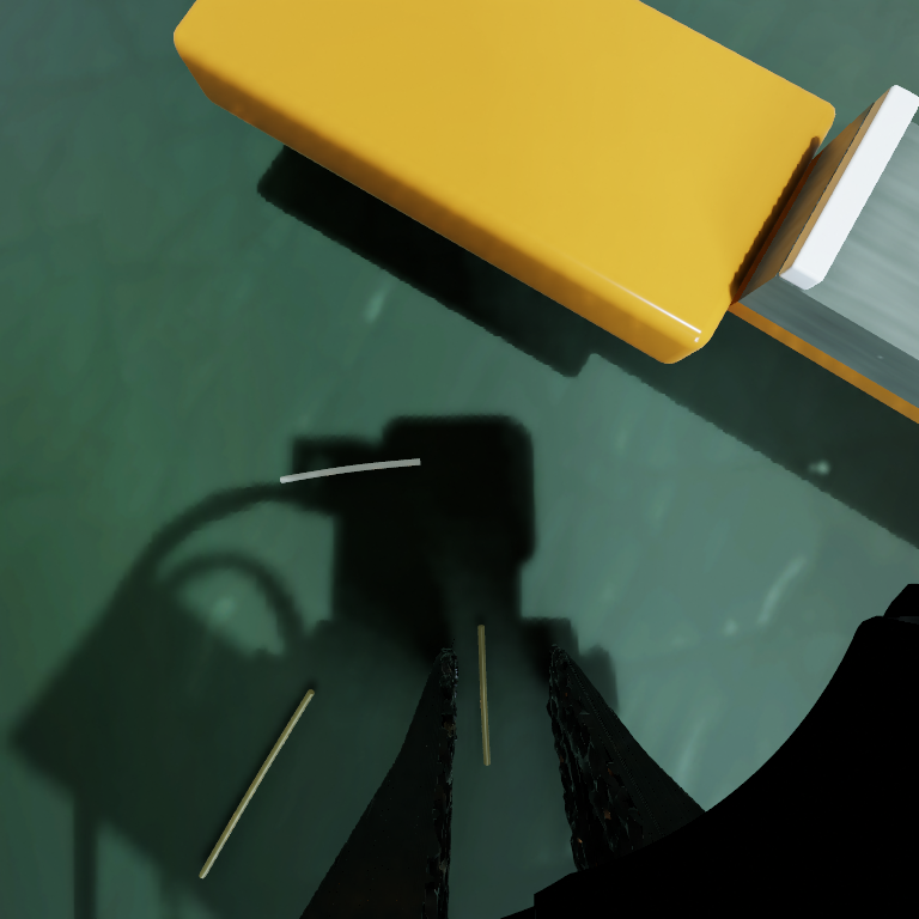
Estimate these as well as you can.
Question: How far past the fingertips, in the pointing direction, is pixel (854, 23)?
A: 184 millimeters
B: 35 millimeters
C: 61 millimeters
D: 106 millimeters
Answer: D

Question: Figure out the distance from the fingertips to pixel (649, 414).
A: 61 millimeters
B: 86 millimeters
C: 43 millimeters
Answer: B

Question: pixel (659, 123) less than 60 millimeters from the end effector fingertips
A: Yes
B: No
Answer: B

Question: Do I correct left or right to get aligned with pixel (854, 23)?
A: right
B: left
Answer: A

